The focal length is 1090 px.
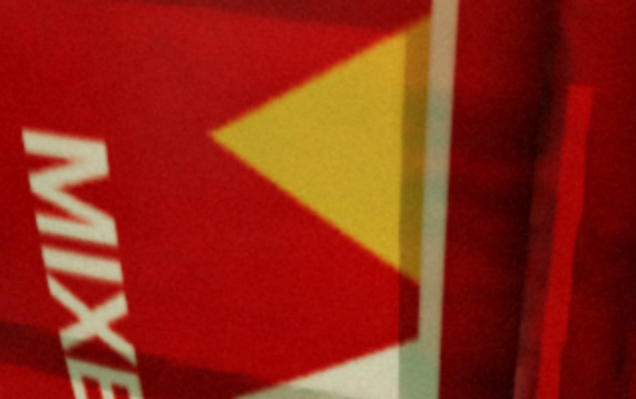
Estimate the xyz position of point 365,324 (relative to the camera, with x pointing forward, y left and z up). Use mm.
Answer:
(67, -3, -8)

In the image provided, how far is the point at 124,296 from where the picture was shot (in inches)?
2.82

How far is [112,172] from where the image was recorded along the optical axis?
0.067 meters

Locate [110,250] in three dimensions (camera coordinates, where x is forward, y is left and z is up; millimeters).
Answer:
(70, 13, -3)

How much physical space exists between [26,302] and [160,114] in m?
0.020

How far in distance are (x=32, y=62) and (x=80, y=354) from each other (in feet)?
0.071

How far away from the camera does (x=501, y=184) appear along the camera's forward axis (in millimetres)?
60

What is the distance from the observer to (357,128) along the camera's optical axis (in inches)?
2.39

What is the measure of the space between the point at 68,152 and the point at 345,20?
2.0 cm

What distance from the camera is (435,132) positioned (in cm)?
6.0

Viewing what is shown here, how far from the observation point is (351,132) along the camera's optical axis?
0.061 meters

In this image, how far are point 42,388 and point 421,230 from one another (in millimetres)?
34

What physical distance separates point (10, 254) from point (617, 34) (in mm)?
43

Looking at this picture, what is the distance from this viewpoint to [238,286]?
68 millimetres

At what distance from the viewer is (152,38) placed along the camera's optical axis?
63 mm

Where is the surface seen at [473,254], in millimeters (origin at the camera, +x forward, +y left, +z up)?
(62, -9, -3)

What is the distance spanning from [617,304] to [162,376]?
1.27 inches

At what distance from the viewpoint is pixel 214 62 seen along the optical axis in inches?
2.44
